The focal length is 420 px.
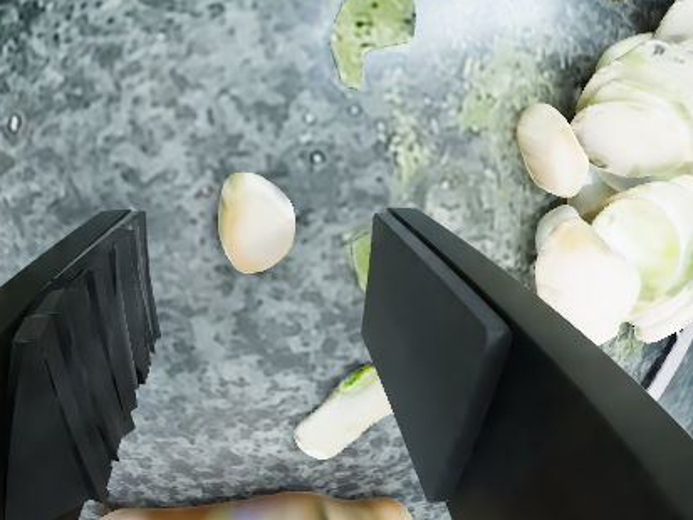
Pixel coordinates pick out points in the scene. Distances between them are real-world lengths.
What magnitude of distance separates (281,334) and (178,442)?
2.51 inches

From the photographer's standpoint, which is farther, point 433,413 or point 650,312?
point 650,312

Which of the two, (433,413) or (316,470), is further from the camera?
(316,470)

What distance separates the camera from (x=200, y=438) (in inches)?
5.62

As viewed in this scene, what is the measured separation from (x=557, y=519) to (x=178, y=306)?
0.391 ft

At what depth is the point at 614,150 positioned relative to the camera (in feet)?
0.385

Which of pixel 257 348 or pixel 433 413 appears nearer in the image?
pixel 433 413

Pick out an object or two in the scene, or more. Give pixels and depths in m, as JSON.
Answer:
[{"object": "white slice", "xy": [653, 329], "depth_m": 0.157}, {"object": "green vegetable scrap", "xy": [380, 22], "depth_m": 0.104}]

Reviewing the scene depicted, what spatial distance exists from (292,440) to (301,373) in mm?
33

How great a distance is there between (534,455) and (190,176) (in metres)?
0.107

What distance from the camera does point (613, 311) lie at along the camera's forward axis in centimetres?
13.3

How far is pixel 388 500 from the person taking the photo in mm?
163

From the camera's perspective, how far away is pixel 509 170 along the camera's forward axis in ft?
0.423

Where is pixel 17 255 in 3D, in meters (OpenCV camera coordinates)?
(-0.105, -0.004, 0.105)

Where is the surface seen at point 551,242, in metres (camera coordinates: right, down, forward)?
(0.067, -0.007, 0.126)

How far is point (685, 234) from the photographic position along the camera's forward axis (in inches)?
4.59

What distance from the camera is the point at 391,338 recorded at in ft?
0.224

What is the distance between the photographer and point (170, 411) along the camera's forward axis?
0.446 feet
